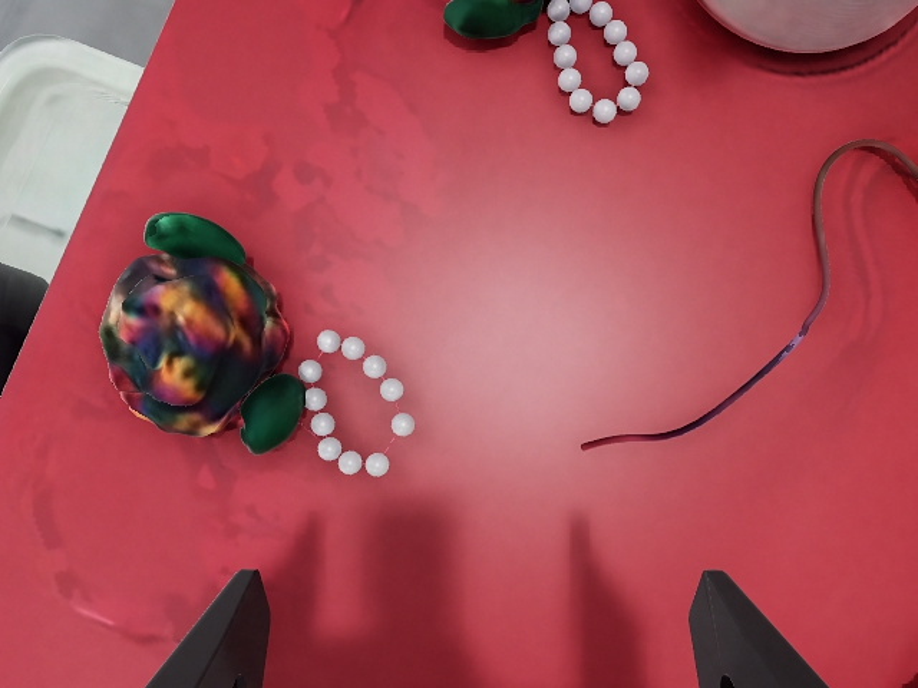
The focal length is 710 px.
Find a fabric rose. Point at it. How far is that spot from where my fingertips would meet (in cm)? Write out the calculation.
Where the fingertips would meet: at (480, 590), depth ~ 11.8 cm
Fabric rose: at (175, 373), depth ~ 18.5 cm
Ahead = object depth - fingertip depth = 18.5 - 11.8 = 6.7 cm
Right of the fingertips ~ -7.7 cm
Down from the fingertips ~ -3.3 cm
Straight-line distance = sqrt(ahead**2 + right**2 + down**2) = sqrt(6.7**2 + (-7.7)**2 + (-3.3)**2) = 10.7 cm
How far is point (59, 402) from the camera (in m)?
0.214
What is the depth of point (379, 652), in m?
0.209
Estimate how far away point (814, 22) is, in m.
0.196
